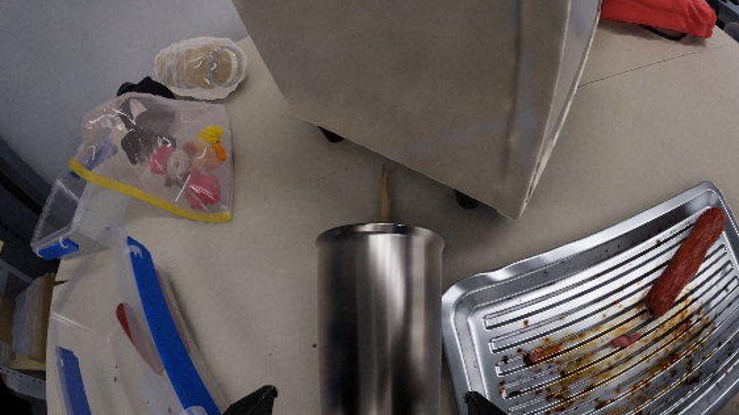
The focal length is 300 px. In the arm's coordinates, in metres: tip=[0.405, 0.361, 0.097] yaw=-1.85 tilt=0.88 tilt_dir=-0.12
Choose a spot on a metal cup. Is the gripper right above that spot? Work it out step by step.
Metal cup: pixel (389, 268)
Going straight down, the gripper lands at: (399, 387)
Gap right in the image: about 0.006 m, ignoring height (the point only appears left of the landing spot because of the viewpoint)
Gap up in the image: about 0.045 m
Image right, in the arm's axes = (cos(yaw), sin(yaw)) = (cos(-1.85), sin(-1.85)) = (-0.276, -0.961)
Image up, in the arm's axes = (-sin(yaw), cos(yaw)) = (0.961, -0.276)
Move = gap right * image right + gap up * image up = 0.006 * (-0.276, -0.961) + 0.045 * (0.961, -0.276) = (0.042, -0.018) m
Target = tip + move = (0.405, 0.361) + (0.042, -0.018) = (0.447, 0.343) m
Length of the move = sqrt(0.042^2 + (-0.018)^2) = 0.046 m
Lined up (within 0.02 m)? 0.046 >= 0.02, so no
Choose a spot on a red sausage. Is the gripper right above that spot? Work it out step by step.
Red sausage: pixel (679, 272)
Going straight down, the gripper lands at: (399, 387)
Gap right in the image: about 0.152 m
Gap up in the image: about 0.030 m
Image right, in the arm's axes = (cos(yaw), sin(yaw)) = (cos(-1.85), sin(-1.85)) = (-0.276, -0.961)
Image up, in the arm's axes = (-sin(yaw), cos(yaw)) = (0.961, -0.276)
Move = gap right * image right + gap up * image up = 0.152 * (-0.276, -0.961) + 0.030 * (0.961, -0.276) = (-0.013, -0.154) m
Target = tip + move = (0.405, 0.361) + (-0.013, -0.154) = (0.392, 0.207) m
Length of the move = sqrt((-0.013)^2 + (-0.154)^2) = 0.155 m
Lined up (within 0.02 m)? 0.155 >= 0.02, so no
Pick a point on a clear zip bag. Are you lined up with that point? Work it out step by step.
Clear zip bag: pixel (193, 145)
Going straight down, the gripper lands at: (399, 387)
Gap right in the image: about -0.164 m
Gap up in the image: about 0.158 m
Image right, in the arm's axes = (cos(yaw), sin(yaw)) = (cos(-1.85), sin(-1.85)) = (-0.276, -0.961)
Image up, in the arm's axes = (-sin(yaw), cos(yaw)) = (0.961, -0.276)
Move = gap right * image right + gap up * image up = -0.164 * (-0.276, -0.961) + 0.158 * (0.961, -0.276) = (0.197, 0.114) m
Target = tip + move = (0.405, 0.361) + (0.197, 0.114) = (0.602, 0.475) m
Length of the move = sqrt(0.197^2 + 0.114^2) = 0.228 m
Lined up (within 0.02 m)? 0.228 >= 0.02, so no
